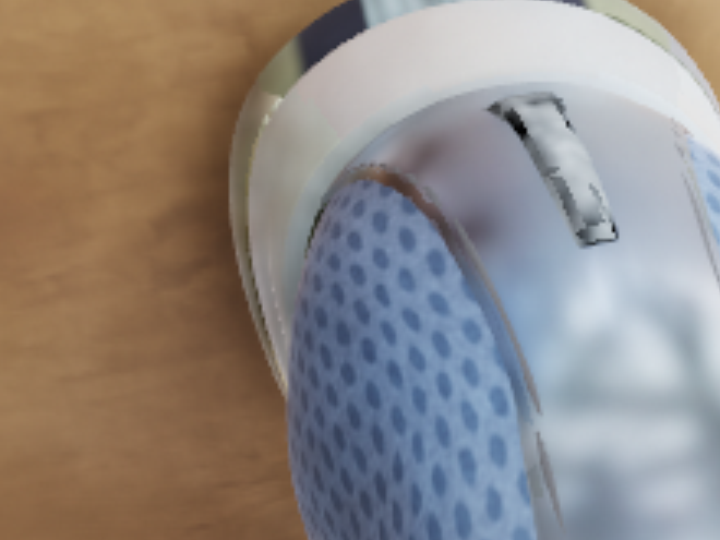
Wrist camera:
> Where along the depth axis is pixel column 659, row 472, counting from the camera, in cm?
8.2 centimeters
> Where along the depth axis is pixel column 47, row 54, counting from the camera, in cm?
16.2 centimeters
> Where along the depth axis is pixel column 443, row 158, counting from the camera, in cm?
11.1 centimeters
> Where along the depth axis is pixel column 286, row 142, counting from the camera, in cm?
14.1 centimeters
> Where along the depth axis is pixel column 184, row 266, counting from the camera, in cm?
18.3 centimeters
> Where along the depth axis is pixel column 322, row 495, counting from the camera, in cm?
11.3 centimeters
